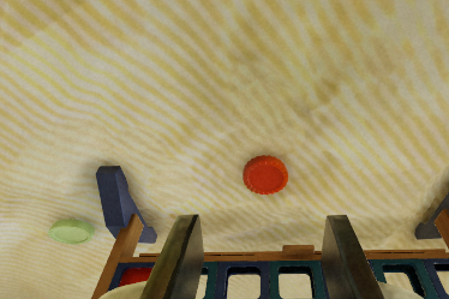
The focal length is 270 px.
Does a 46 mm opening suffice to grasp the red disc near (259, 172) across its width?

Yes

